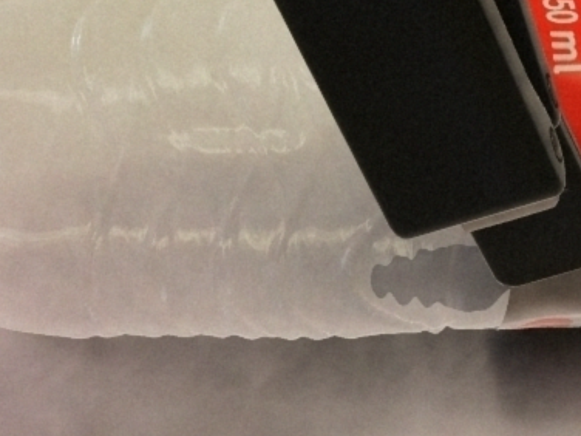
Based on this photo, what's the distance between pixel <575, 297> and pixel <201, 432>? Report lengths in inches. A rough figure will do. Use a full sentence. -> Going straight from pixel <575, 297> to pixel <201, 432> covers 3 inches.
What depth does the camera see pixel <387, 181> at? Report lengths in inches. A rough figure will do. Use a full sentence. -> The camera depth at pixel <387, 181> is 15 inches.
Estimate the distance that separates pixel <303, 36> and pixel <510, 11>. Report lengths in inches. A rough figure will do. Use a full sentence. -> A string stretched from pixel <303, 36> to pixel <510, 11> would measure 2 inches.
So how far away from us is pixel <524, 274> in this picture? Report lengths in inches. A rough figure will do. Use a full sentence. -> The distance from the camera to pixel <524, 274> is 17 inches.
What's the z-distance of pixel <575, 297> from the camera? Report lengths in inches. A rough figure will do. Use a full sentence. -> Looking through the camera, pixel <575, 297> is about 19 inches away.
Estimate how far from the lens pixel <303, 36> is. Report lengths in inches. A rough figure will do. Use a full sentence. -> Seen from the camera, pixel <303, 36> lies at a depth of 14 inches.
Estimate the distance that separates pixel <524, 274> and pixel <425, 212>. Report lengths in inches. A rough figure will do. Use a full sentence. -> The direct distance between pixel <524, 274> and pixel <425, 212> works out to 2 inches.
